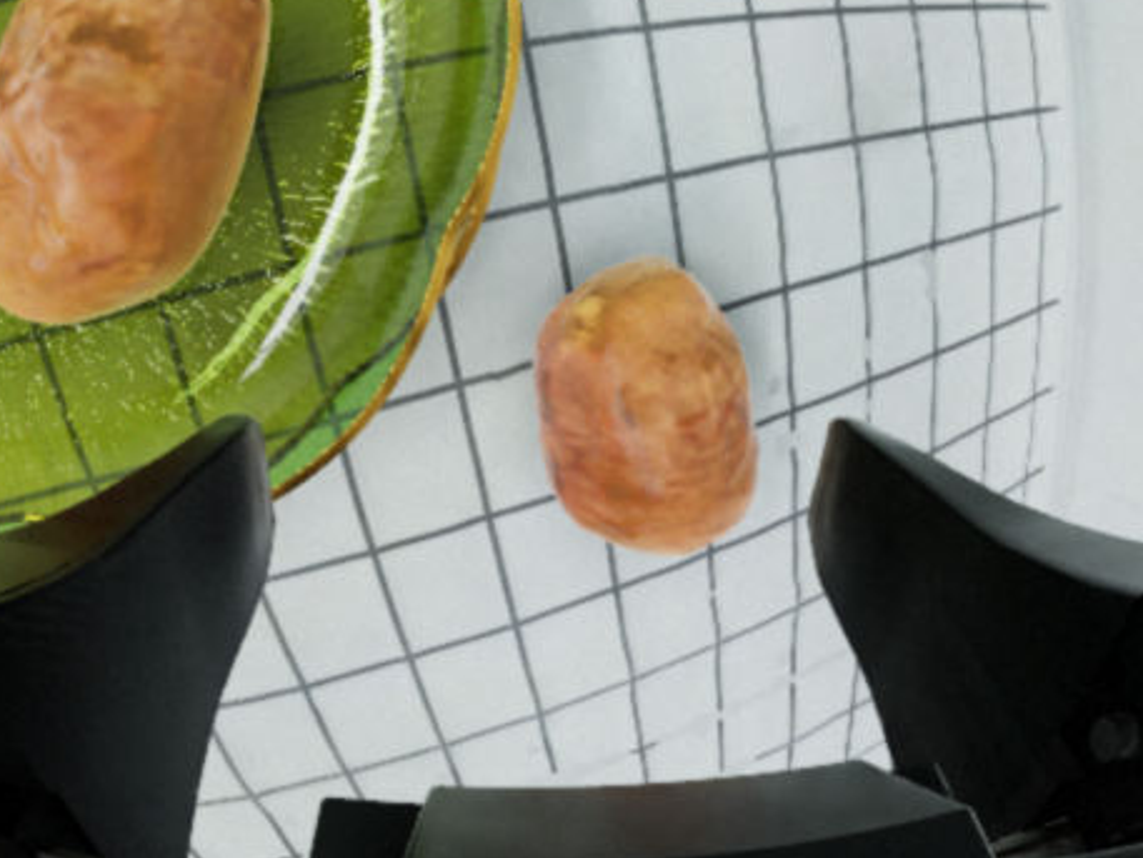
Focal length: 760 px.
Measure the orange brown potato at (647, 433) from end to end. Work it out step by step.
True span ≈ 8.3 cm
Edge pixels: (622, 263), (666, 554)
Span in pixels = √((666 - 622)² + (554 - 263)²) = 294 px
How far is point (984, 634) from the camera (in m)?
0.068
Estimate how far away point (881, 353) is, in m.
0.281
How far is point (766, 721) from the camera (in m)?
0.316
